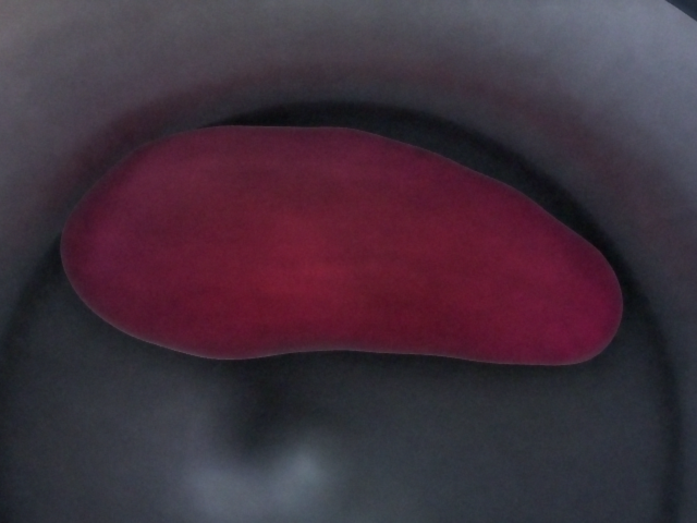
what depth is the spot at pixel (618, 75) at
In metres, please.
0.141

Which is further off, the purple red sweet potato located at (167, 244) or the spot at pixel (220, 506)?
spot at pixel (220, 506)

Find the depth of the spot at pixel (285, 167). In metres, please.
0.167

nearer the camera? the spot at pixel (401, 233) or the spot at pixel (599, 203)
spot at pixel (401, 233)

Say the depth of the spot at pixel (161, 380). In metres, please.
0.201

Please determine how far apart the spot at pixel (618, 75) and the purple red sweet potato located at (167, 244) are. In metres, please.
0.081

